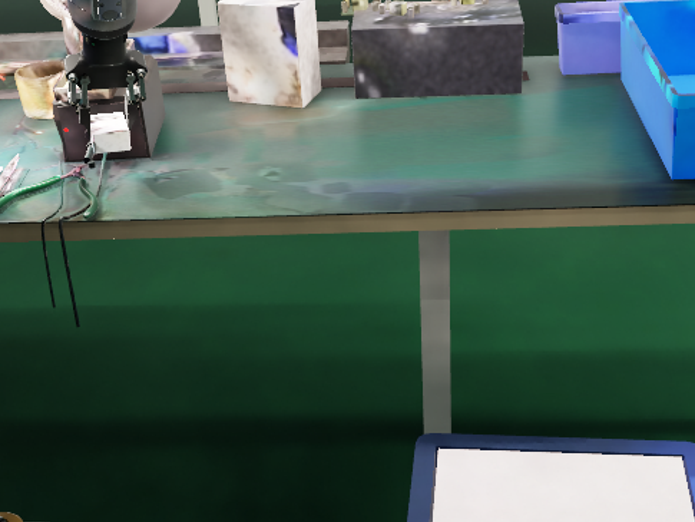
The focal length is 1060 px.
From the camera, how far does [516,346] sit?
2.242 m

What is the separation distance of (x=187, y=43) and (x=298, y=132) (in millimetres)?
405

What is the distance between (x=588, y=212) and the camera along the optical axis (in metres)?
1.257

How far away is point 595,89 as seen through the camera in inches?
61.03

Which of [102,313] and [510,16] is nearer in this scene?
[510,16]

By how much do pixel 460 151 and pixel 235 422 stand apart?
90.1 centimetres

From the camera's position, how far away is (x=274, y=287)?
2503 mm

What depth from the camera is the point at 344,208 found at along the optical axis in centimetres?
127.6

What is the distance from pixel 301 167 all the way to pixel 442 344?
32.1 cm

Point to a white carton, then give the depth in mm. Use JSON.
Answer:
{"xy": [254, 35], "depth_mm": 1519}

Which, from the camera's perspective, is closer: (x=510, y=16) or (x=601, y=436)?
(x=510, y=16)

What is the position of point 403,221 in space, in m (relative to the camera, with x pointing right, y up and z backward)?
(0.067, 0.047, -1.274)

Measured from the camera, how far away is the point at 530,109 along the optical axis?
1.500 m

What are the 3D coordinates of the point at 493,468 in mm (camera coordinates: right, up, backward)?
(183, -259, -1318)

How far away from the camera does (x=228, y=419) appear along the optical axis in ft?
6.848

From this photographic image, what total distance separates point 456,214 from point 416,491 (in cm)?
34.1

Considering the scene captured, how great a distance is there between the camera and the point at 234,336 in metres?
2.337

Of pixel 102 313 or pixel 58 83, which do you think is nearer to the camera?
pixel 58 83
